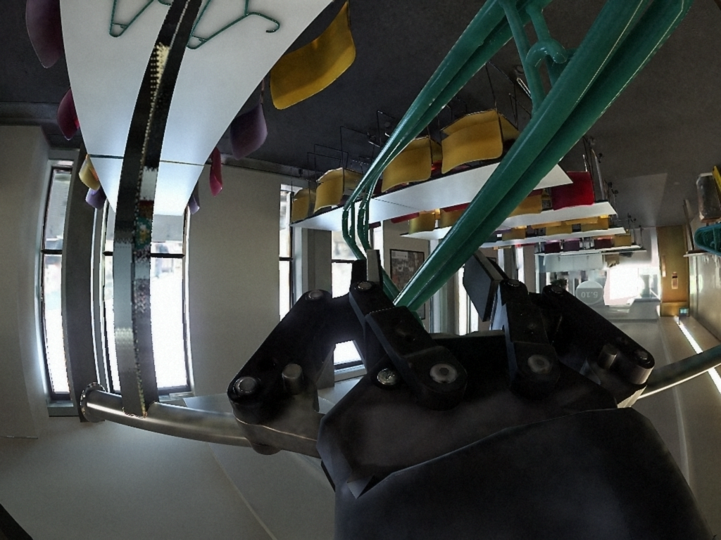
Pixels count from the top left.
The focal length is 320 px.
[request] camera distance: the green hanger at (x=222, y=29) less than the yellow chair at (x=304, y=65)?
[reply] Yes
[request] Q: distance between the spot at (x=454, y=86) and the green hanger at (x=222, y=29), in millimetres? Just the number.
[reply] 934
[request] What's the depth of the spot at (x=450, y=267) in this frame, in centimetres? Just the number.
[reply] 14.9
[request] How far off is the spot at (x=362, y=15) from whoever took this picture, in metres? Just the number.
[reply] 1.399
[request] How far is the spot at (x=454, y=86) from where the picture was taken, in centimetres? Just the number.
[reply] 13.7
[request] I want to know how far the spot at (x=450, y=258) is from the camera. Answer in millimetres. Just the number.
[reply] 147
